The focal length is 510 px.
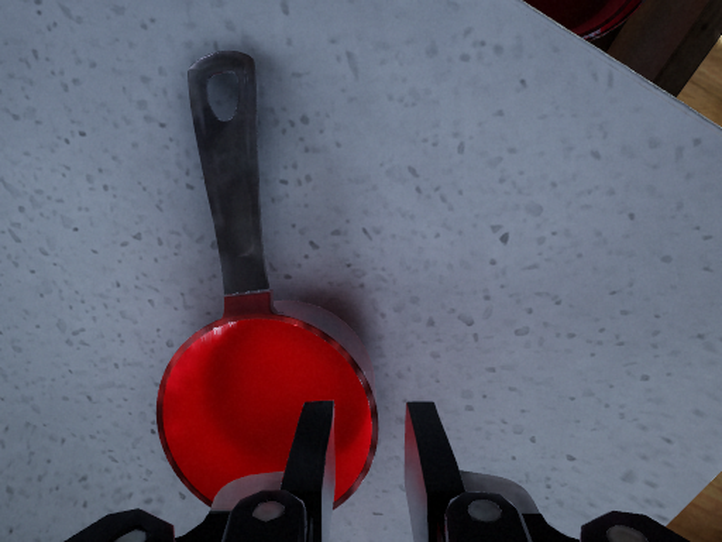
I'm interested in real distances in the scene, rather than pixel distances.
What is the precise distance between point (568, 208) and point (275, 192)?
0.297 ft

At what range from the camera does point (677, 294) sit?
0.161m

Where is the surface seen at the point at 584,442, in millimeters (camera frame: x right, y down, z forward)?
(79, 60, 180)

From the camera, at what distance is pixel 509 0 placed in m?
0.139

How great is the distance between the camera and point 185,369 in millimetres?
153

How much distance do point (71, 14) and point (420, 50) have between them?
0.102 m

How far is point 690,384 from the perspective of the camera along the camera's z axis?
0.170 metres

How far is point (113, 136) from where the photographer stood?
15.9 cm

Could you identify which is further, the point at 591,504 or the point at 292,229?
the point at 591,504

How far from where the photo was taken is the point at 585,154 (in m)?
0.150

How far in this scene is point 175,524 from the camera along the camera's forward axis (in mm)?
205

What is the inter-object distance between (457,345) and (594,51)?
96 mm

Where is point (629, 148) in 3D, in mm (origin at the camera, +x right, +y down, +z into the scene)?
(78, -36, 149)

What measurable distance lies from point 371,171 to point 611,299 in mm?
87

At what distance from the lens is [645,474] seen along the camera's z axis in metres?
0.182

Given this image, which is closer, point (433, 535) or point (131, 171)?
point (433, 535)

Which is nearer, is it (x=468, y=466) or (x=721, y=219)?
(x=721, y=219)

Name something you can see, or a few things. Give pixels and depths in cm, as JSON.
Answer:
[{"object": "measuring cup", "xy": [223, 414], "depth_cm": 17.5}]
